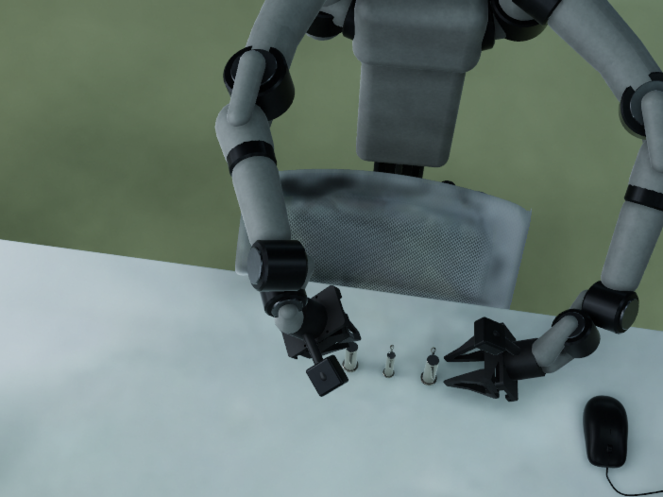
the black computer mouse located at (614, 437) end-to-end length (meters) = 0.1
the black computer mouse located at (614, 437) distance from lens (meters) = 1.5
